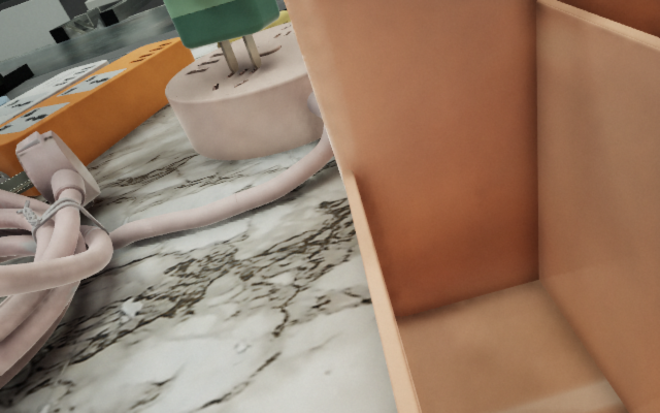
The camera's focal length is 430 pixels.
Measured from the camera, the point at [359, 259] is 4.7 inches away.
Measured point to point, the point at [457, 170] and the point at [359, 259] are 2.0 inches apart.
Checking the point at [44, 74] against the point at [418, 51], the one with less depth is the point at [418, 51].
